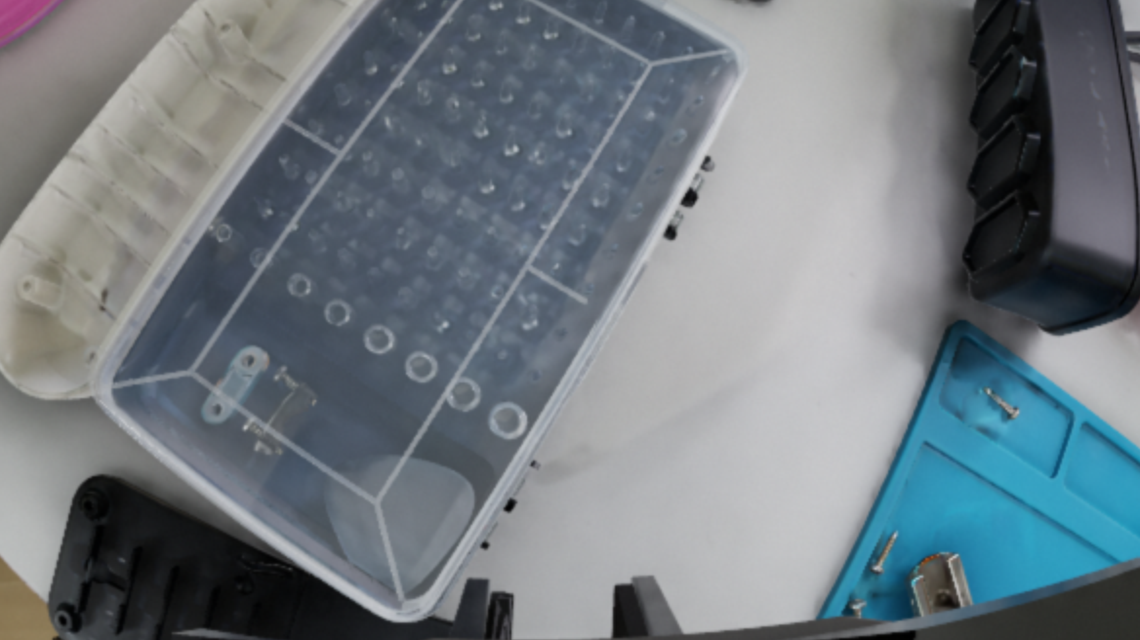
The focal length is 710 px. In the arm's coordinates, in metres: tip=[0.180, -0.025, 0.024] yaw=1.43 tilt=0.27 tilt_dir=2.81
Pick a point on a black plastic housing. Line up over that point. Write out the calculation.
Black plastic housing: pixel (1062, 92)
Where the gripper would land: (534, 559)
Gap right in the image ≈ 0.158 m
Gap up in the image ≈ 0.123 m
Image right, in the arm's axes = (cos(yaw), sin(yaw)) = (cos(1.43), sin(1.43)) = (0.140, 0.990)
Image up, in the arm's axes = (-sin(yaw), cos(yaw)) = (-0.990, 0.140)
Move = gap right × image right + gap up × image up = 0.158 × (0.140, 0.990) + 0.123 × (-0.990, 0.140) = (-0.100, 0.174) m
Target = tip + move = (0.180, -0.025) + (-0.100, 0.174) = (0.080, 0.149) m
Distance to move = √((-0.100)² + 0.174²) = 0.201 m
Lined up already (within 0.02 m)? 0.201 ≥ 0.02, so no
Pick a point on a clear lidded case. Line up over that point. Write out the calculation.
Clear lidded case: pixel (325, 350)
Where the gripper would land: (534, 559)
Gap right in the image ≈ -0.045 m
Gap up in the image ≈ 0.051 m
Image right, in the arm's axes = (cos(yaw), sin(yaw)) = (cos(1.43), sin(1.43)) = (0.140, 0.990)
Image up, in the arm's axes = (-sin(yaw), cos(yaw)) = (-0.990, 0.140)
Move = gap right × image right + gap up × image up = -0.045 × (0.140, 0.990) + 0.051 × (-0.990, 0.140) = (-0.057, -0.037) m
Target = tip + move = (0.180, -0.025) + (-0.057, -0.037) = (0.123, -0.062) m
Distance to move = √((-0.057)² + (-0.037)²) = 0.068 m
Lined up already (within 0.02 m)? 0.068 ≥ 0.02, so no
